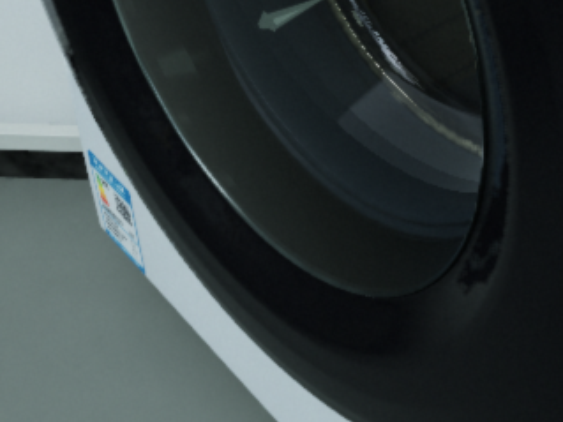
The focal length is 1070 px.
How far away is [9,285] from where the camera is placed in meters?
0.980

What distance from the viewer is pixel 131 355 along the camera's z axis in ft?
3.042

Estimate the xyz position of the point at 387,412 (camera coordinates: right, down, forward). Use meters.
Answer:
(0.054, 0.102, 0.541)

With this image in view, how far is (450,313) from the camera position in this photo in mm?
461

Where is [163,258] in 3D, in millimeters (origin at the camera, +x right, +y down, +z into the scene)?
(-95, 38, 865)

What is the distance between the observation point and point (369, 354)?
532 millimetres

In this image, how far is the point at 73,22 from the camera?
0.645 meters

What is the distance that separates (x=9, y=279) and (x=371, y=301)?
0.537 meters

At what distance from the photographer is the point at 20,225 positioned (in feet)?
3.382

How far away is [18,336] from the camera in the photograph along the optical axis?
0.941 meters

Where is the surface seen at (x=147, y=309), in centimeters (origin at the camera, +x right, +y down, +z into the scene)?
(-12.0, 8.8, 96.1)

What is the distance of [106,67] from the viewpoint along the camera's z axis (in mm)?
647

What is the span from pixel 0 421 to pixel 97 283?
157mm

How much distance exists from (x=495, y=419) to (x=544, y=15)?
204mm

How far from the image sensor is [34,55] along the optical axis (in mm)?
974
